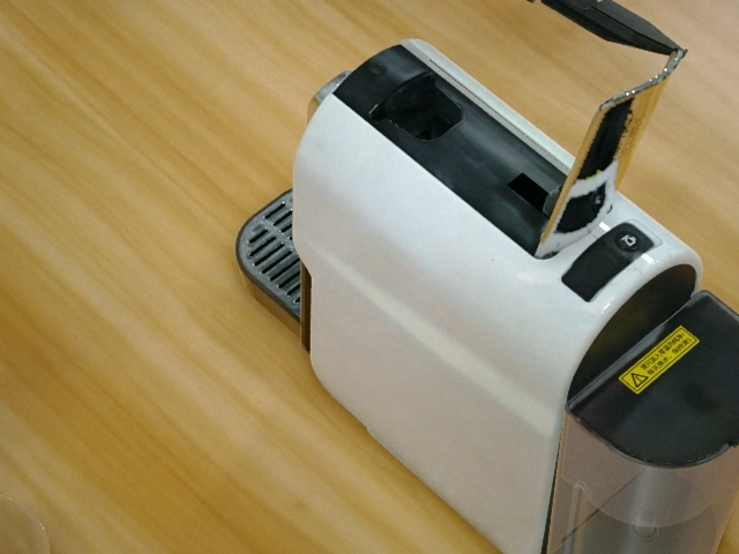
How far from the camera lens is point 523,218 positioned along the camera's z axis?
1.203 metres

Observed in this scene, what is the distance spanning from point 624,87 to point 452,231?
1.175 feet

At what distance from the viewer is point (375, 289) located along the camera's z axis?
1275 millimetres

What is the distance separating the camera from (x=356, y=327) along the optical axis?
4.325 ft

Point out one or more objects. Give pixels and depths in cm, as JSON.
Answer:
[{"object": "drip grille", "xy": [247, 234], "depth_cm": 143.0}]

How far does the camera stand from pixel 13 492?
135.7cm

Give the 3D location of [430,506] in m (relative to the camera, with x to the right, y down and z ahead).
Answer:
(0.033, 0.124, 1.358)

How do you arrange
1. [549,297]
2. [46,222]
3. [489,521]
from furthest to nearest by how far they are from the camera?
[46,222]
[489,521]
[549,297]

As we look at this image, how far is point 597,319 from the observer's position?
1.173 metres

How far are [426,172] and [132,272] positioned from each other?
0.283 metres

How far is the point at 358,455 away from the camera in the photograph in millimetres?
1376

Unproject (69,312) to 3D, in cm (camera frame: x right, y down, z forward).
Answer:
(-17.1, 2.0, 142.8)

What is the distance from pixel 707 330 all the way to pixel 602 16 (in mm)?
170

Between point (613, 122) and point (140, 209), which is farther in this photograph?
point (140, 209)

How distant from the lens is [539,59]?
1547mm

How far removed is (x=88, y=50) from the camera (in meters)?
1.543

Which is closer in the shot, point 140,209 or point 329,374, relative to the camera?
point 329,374

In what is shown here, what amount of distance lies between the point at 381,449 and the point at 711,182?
0.274m
